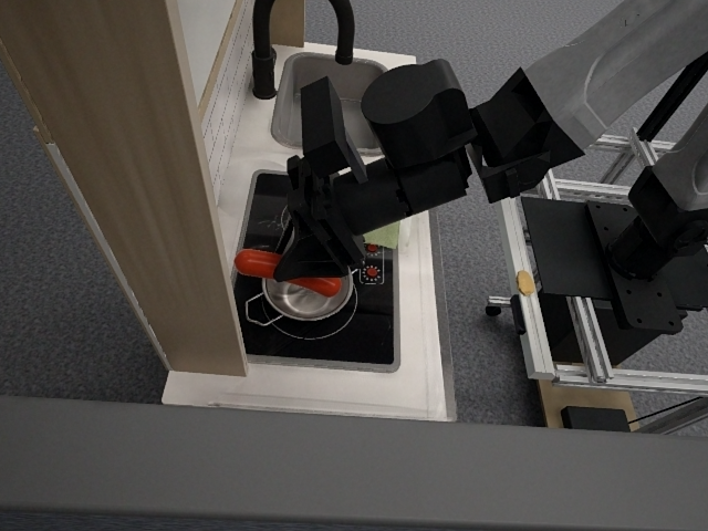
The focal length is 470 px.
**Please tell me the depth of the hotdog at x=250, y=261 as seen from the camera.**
45.6 cm.

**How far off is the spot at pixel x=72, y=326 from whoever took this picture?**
116.1 cm.

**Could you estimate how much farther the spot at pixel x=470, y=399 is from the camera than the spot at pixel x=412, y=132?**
83.5 cm.

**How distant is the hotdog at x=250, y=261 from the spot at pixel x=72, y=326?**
93.2 cm.

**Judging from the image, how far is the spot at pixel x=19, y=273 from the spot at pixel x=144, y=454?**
129.3 cm.

